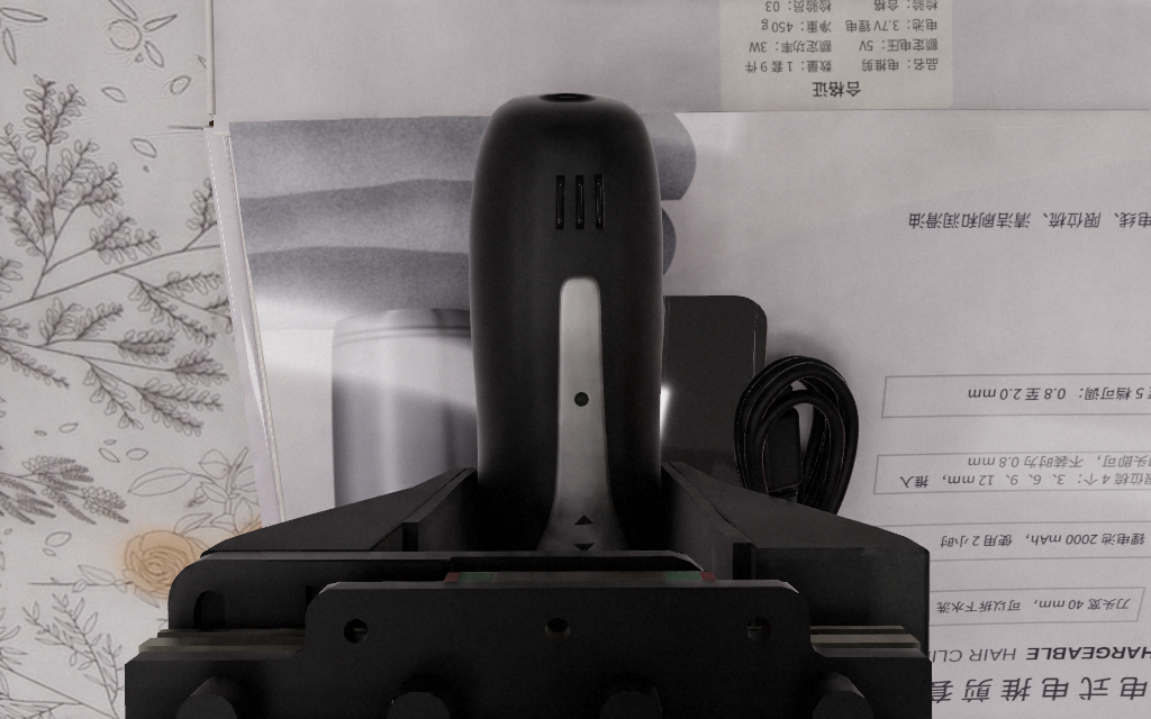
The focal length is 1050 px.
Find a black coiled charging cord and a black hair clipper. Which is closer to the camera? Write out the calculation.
Black coiled charging cord: pixel (775, 473), depth ≈ 23.8 cm
Black hair clipper: pixel (537, 287), depth ≈ 16.0 cm
Depths: 16.0 < 23.8
Answer: black hair clipper
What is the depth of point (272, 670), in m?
0.104
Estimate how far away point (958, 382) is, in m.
0.245
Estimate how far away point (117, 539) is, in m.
0.333
